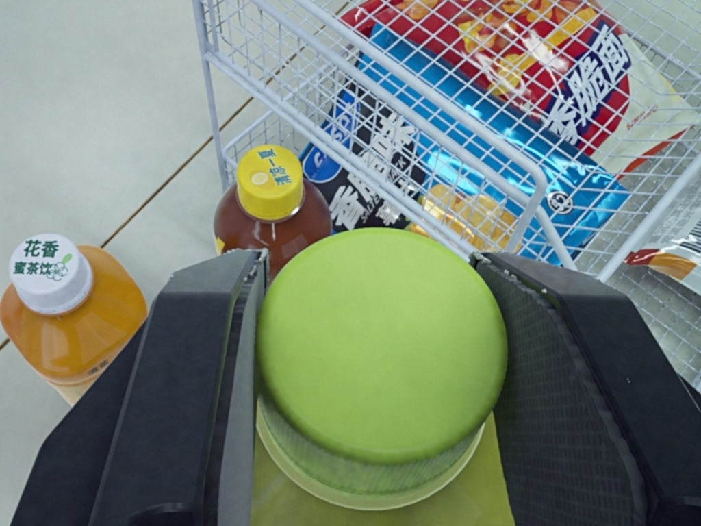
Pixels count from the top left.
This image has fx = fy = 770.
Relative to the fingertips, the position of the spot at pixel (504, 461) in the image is lower.
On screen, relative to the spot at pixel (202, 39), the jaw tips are lower.
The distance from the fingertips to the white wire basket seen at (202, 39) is 289 millimeters.
